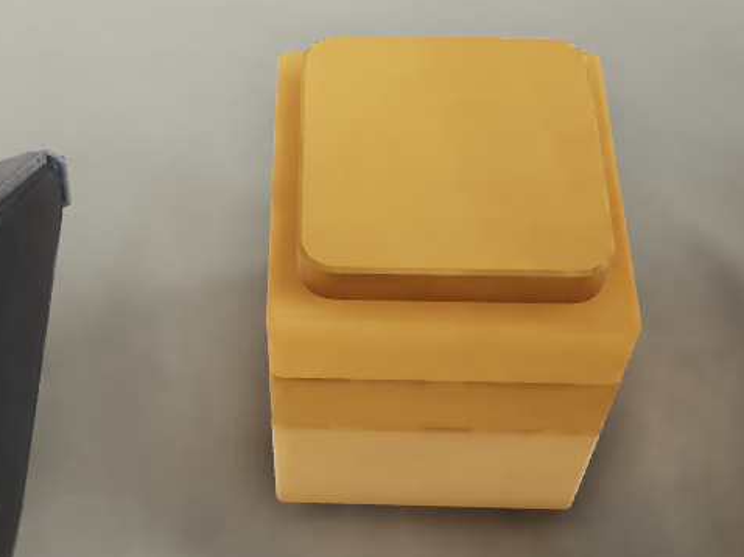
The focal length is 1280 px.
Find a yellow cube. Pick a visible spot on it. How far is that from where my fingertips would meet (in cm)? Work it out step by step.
Where the fingertips would meet: pixel (483, 166), depth ≈ 10.6 cm
Yellow cube: pixel (481, 290), depth ≈ 10.7 cm
Forward = object depth - fingertip depth = 10.7 - 10.6 = 0.1 cm
Right of the fingertips ≈ 0.0 cm
Down from the fingertips ≈ 1.0 cm
Distance = sqrt(forward^2 + right^2 + down^2) = sqrt(0.1^2 + 0.0^2 + 1.0^2) = 1.0 cm
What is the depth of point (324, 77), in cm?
11.9
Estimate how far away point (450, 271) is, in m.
0.106
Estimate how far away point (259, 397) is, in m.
0.148
